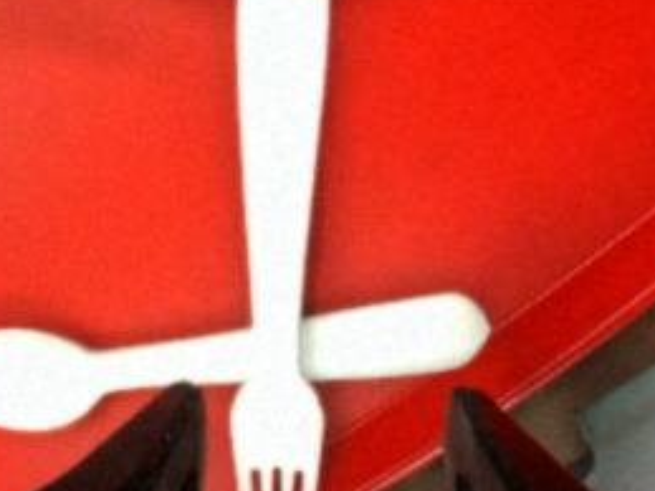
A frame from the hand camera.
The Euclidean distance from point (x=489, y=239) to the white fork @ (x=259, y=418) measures 0.079 meters.
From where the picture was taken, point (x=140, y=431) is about 0.076 meters away.
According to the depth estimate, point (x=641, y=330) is 0.180 meters from the camera.
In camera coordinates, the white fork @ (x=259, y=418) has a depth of 0.173 meters.
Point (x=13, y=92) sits 0.151 meters from the camera.
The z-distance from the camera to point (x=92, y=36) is 0.147 meters.
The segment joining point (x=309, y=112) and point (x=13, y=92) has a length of 0.078 meters.
